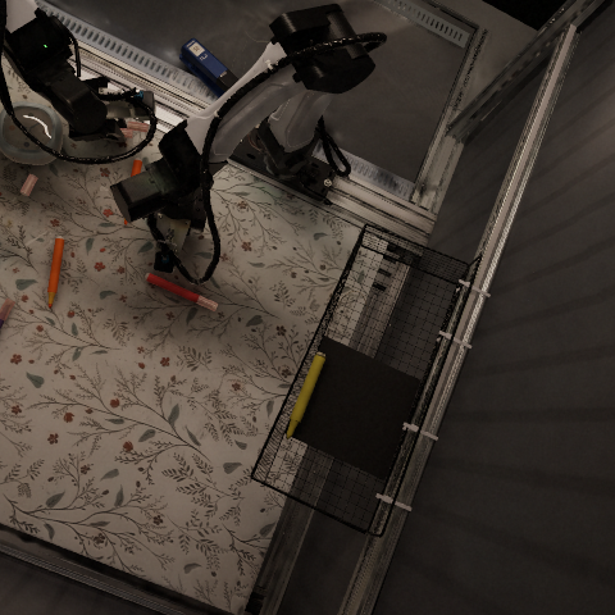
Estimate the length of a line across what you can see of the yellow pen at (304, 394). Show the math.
Actual size ≈ 12.1 cm
Opposite edges: (287, 439), (322, 352)
Size in the image = sqrt((322 - 287)^2 + (439 - 352)^2) = 94 px
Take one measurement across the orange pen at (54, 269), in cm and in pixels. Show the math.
Actual size ≈ 12.3 cm
Opposite edges: (49, 308), (60, 235)
Size in the image = sqrt((60 - 49)^2 + (308 - 235)^2) = 74 px
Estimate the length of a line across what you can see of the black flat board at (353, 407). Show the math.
Actual size ≈ 13.9 cm
Opposite edges: (331, 455), (376, 360)
Size in the image = sqrt((376 - 331)^2 + (455 - 360)^2) = 105 px
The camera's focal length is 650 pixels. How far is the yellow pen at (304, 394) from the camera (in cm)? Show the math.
Distance = focal length * actual size / size in the image = 650 * 12.1 / 94 = 83.7 cm
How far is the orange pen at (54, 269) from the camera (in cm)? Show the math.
Distance = focal length * actual size / size in the image = 650 * 12.3 / 74 = 108.0 cm
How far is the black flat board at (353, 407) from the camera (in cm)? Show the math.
Distance = focal length * actual size / size in the image = 650 * 13.9 / 105 = 86.0 cm
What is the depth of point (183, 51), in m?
1.168
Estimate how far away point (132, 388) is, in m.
1.079
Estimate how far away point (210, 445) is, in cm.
108.9
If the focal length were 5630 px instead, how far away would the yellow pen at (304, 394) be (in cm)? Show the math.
Distance = focal length * actual size / size in the image = 5630 * 12.1 / 94 = 724.7 cm
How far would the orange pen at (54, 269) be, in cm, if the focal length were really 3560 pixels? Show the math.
Distance = focal length * actual size / size in the image = 3560 * 12.3 / 74 = 591.7 cm
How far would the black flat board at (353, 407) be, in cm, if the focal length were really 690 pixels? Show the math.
Distance = focal length * actual size / size in the image = 690 * 13.9 / 105 = 91.3 cm
